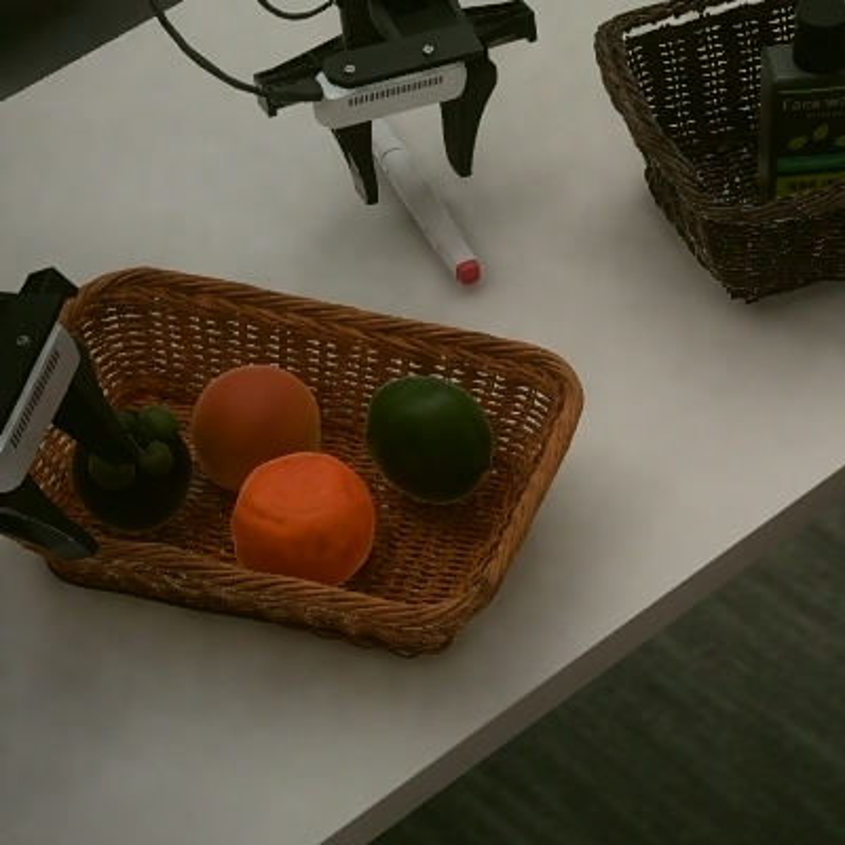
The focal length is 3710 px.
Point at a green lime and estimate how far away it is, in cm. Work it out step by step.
Position in the image: (446, 442)
Opposite edges: (379, 388), (477, 486)
Size in the image = √((477 − 379)² + (486 − 388)²) = 139 px
Actual size ≈ 7.3 cm
Distance = focal length × actual size / size in the image = 3710 × 7.3 / 139 = 194.8 cm
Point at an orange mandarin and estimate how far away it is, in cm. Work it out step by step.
Position in the image: (301, 493)
Opposite edges: (237, 502), (373, 529)
Size in the image = √((373 − 237)² + (529 − 502)²) = 139 px
Actual size ≈ 7.1 cm
Distance = focal length × actual size / size in the image = 3710 × 7.1 / 139 = 189.5 cm
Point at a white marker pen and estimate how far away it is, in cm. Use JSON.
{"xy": [429, 203], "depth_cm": 214.4}
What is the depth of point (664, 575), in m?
1.949
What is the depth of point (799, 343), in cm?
208.0
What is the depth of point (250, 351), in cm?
201.0
